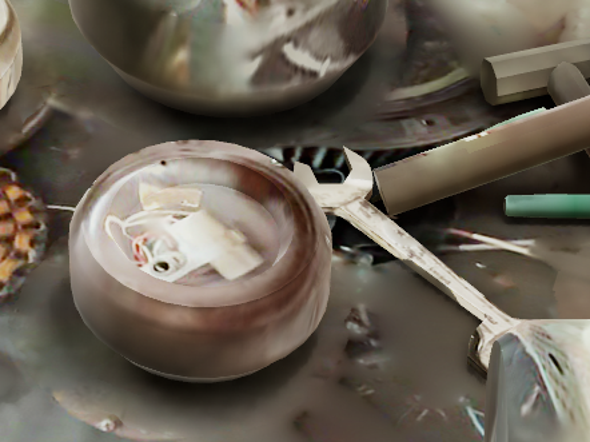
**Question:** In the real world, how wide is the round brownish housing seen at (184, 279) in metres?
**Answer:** 0.16 m or so.

